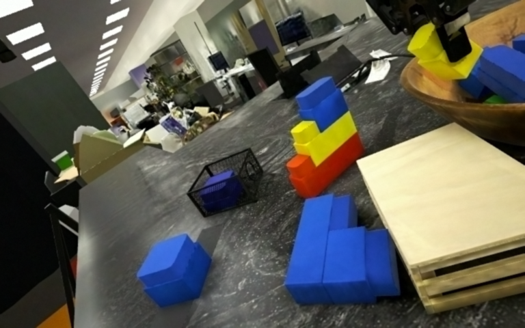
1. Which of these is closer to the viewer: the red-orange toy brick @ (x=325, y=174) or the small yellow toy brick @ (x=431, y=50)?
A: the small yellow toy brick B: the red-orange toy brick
A: the small yellow toy brick
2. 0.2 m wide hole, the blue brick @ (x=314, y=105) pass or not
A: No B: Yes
B: Yes
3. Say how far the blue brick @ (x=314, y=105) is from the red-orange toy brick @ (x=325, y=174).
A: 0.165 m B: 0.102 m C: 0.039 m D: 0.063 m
B: 0.102 m
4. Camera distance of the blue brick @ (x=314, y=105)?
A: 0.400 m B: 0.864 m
A: 0.400 m
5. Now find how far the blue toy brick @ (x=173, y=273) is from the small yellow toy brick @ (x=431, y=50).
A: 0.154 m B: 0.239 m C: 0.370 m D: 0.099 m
C: 0.370 m
